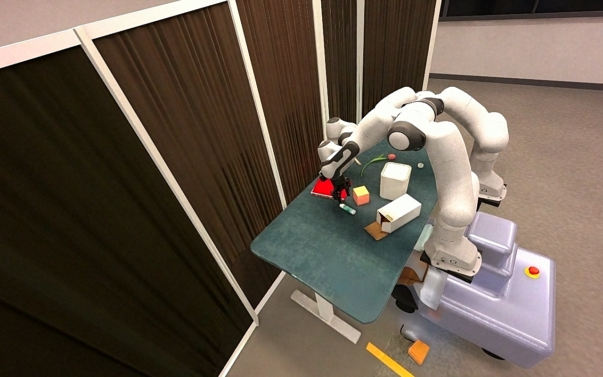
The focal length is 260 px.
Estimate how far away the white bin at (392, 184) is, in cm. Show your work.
Actual size: about 20.6 cm
Opposite edges: (389, 199), (398, 163)
Apparent size = sqrt((398 - 389)^2 + (199 - 163)^2) = 37 px
Depth = focal length * actual size / apparent size = 260 * 20.6 / 37 = 144.8 cm
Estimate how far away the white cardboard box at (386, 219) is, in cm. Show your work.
Actual size: about 29.0 cm
Opposite edges: (367, 231), (416, 201)
Apparent size = sqrt((416 - 367)^2 + (231 - 201)^2) = 57 px
Depth = focal length * actual size / apparent size = 260 * 29.0 / 57 = 132.3 cm
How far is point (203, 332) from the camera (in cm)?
129.4
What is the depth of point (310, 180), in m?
1.93
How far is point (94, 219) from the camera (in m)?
0.76
